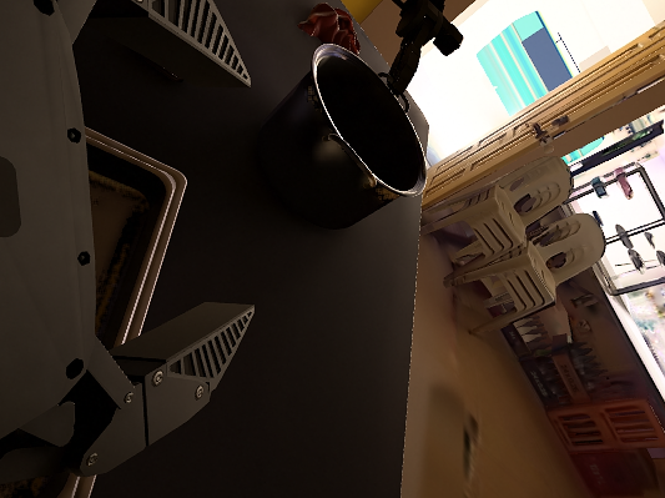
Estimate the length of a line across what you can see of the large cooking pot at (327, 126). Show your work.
Actual span ≈ 23.2 cm
Opposite edges: (307, 73), (371, 213)
Span in pixels = √((371 - 307)² + (213 - 73)²) = 154 px
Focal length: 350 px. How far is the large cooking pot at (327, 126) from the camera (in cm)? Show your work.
Distance from the camera = focal length · actual span / span in pixels = 350 · 23.2 / 154 = 52.7 cm
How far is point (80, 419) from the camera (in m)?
0.099
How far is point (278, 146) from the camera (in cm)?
53.7
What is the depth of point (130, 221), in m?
0.376
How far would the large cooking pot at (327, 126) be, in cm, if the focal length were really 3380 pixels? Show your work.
Distance from the camera = focal length · actual span / span in pixels = 3380 · 23.2 / 154 = 509.2 cm
